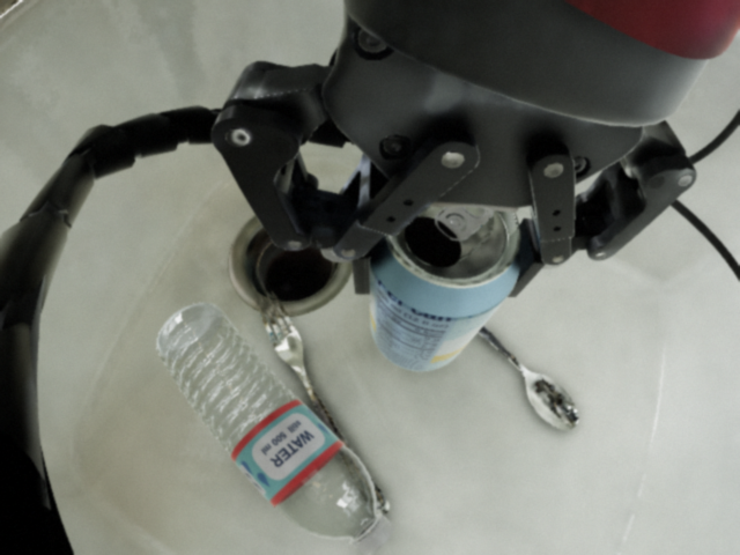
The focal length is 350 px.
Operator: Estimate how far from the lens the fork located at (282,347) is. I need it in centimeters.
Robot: The fork located at (282,347) sits about 25.5 cm away.
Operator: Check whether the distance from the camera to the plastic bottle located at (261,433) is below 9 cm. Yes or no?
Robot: no
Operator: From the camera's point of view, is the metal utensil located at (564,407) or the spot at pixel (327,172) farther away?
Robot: The spot at pixel (327,172) is the more distant one.
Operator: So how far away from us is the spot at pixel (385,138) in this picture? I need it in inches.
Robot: Looks like 3.1 in.
